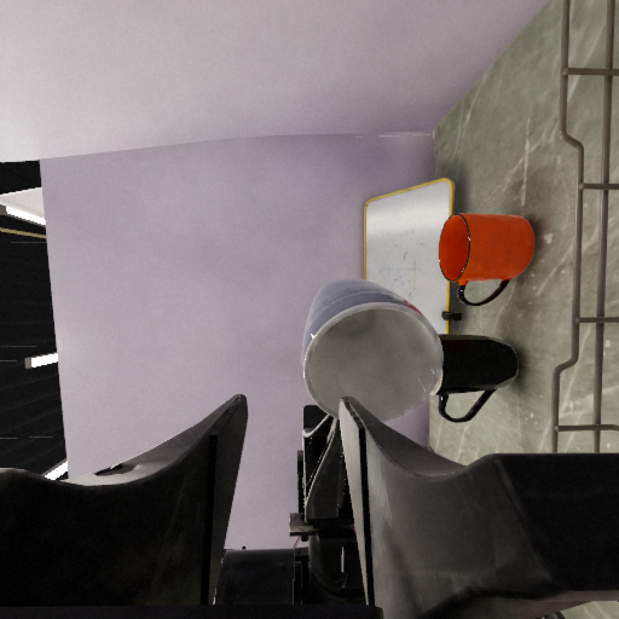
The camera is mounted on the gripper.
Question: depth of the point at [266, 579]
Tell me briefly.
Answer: The depth of the point at [266, 579] is 9.5 inches.

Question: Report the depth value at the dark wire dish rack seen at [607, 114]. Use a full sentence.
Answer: In this image, the depth of the dark wire dish rack seen at [607, 114] is roughly 9.3 inches.

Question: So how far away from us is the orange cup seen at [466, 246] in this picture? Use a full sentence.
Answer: The distance from the camera to the orange cup seen at [466, 246] comes out to 18.4 inches.

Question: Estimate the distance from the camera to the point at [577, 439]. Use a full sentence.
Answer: The distance from the camera to the point at [577, 439] comes out to 13.4 inches.

